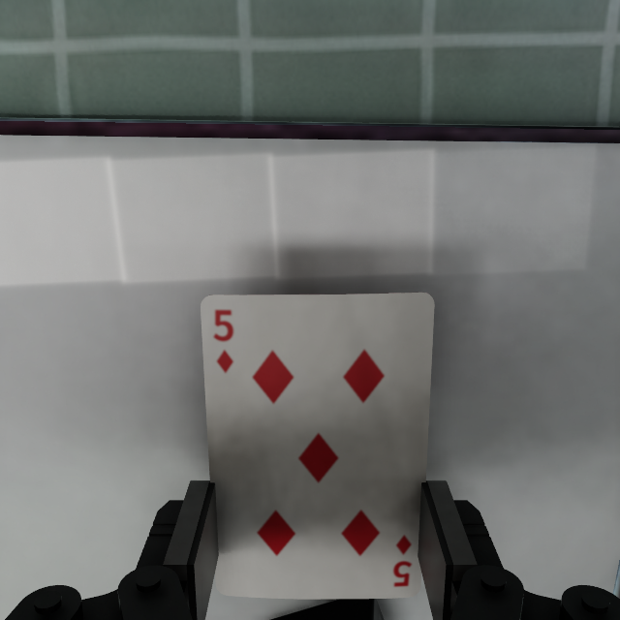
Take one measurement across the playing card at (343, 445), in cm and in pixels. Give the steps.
True span ~ 5.5 cm
Endpoints: (208, 447), (428, 444)
Apparent span = sqrt((428 - 208)**2 + (447 - 444)**2) = 220 px
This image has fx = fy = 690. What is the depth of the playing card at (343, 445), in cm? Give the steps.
Distance = focal length * true span / apparent span = 690 * 5.5 / 220 = 17.2 cm
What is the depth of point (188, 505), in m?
0.17
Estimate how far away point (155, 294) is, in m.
0.19
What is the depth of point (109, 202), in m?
0.18
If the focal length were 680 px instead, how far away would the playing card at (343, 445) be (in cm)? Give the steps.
Distance = focal length * true span / apparent span = 680 * 5.5 / 220 = 17.0 cm
